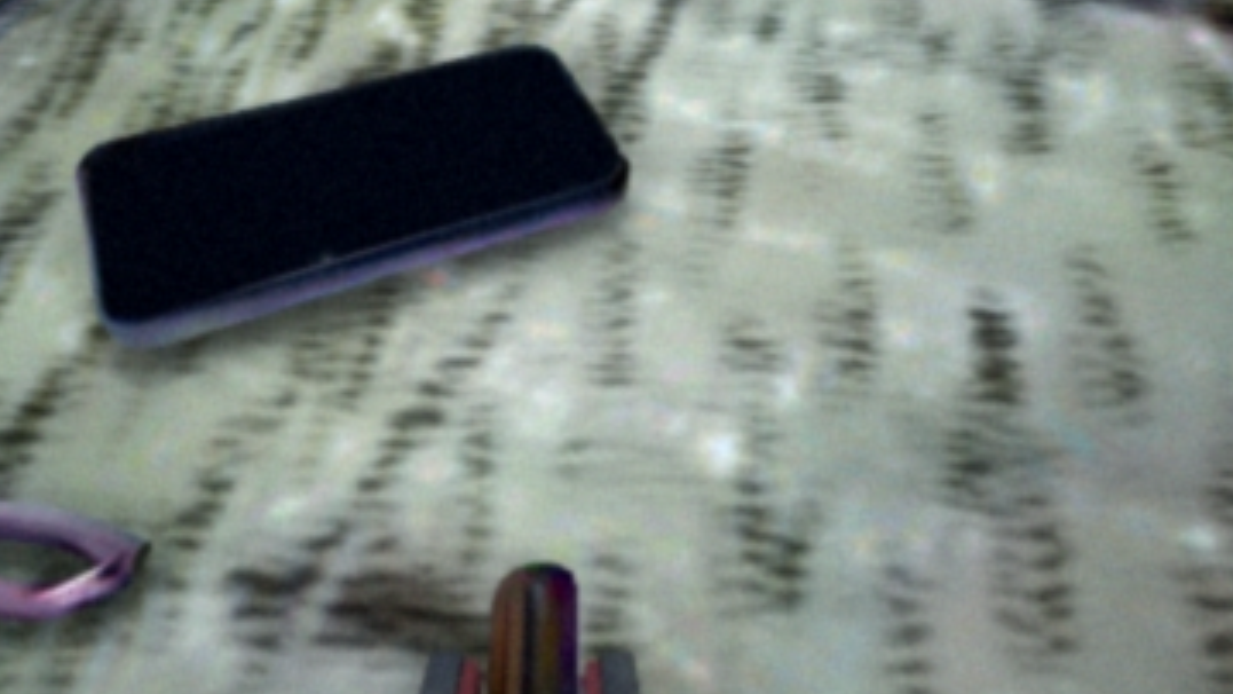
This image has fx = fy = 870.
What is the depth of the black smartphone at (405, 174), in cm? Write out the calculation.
Actual size ~ 14.0 cm
Edges: (90, 254), (603, 125)
Apparent size = sqrt((603 - 90)**2 + (254 - 125)**2) = 529 px
Depth = focal length * actual size / apparent size = 870 * 14.0 / 529 = 23.0 cm
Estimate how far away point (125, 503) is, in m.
0.20
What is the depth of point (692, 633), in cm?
17.9
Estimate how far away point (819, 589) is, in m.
0.18
